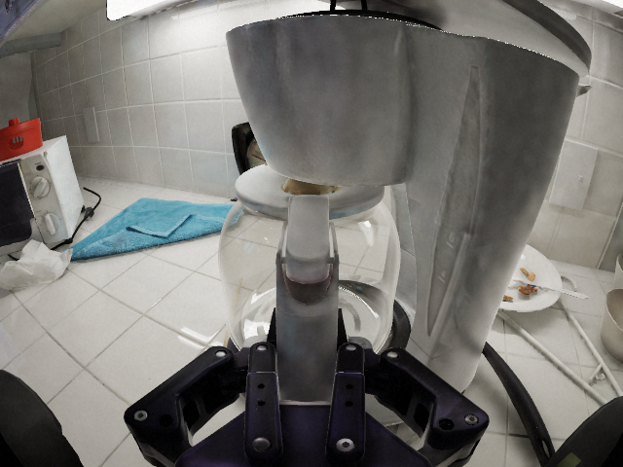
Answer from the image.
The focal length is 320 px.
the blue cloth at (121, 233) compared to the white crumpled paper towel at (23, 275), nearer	The white crumpled paper towel.
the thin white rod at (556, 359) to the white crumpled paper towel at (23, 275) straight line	800 mm.
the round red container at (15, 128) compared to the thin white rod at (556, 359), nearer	The thin white rod.
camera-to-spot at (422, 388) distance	111 mm.
